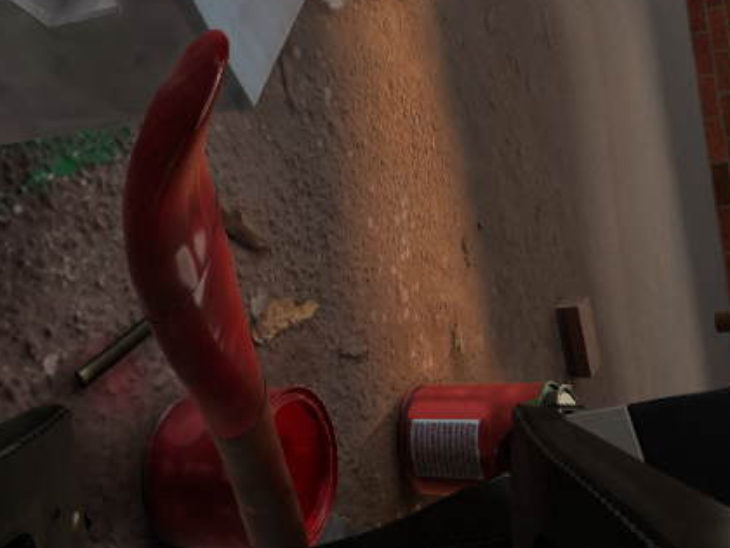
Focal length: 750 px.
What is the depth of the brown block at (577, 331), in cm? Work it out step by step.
Actual span ≈ 11.1 cm
Edge pixels: (571, 297), (586, 377)
Apparent span = √((586 - 571)² + (377 - 297)²) = 81 px
Distance from the camera = focal length × actual span / apparent span = 750 × 11.1 / 81 = 102.8 cm
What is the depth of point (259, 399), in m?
0.124
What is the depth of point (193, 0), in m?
0.211
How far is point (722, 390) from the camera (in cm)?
16.5
